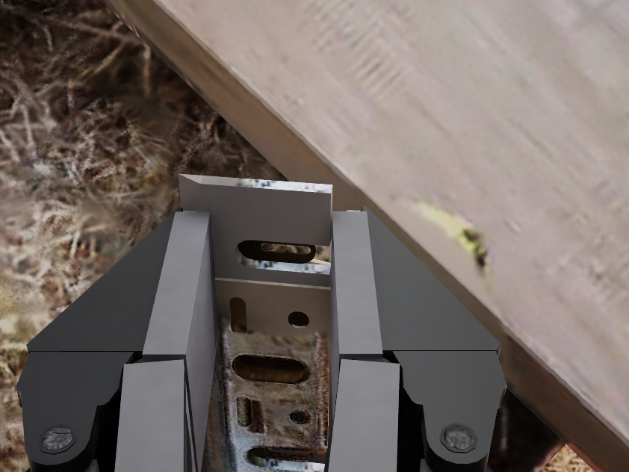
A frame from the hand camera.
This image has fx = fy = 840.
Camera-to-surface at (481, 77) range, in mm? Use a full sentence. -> From the lens, the surface at (481, 77) is about 269mm away.
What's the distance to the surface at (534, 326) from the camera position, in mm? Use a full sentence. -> The image puts the surface at (534, 326) at a depth of 249mm.
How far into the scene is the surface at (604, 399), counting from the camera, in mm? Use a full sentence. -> From where the picture was taken, the surface at (604, 399) is about 244mm away.
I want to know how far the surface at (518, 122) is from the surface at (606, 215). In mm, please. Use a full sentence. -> Measured in 3D, the distance from the surface at (518, 122) to the surface at (606, 215) is 40mm.
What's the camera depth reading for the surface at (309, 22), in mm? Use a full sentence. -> The image puts the surface at (309, 22) at a depth of 273mm.
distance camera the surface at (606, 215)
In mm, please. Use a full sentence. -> The distance from the camera to the surface at (606, 215) is 258mm.
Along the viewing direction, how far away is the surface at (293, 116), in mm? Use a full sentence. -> Measured from the camera, the surface at (293, 116) is 265mm away.
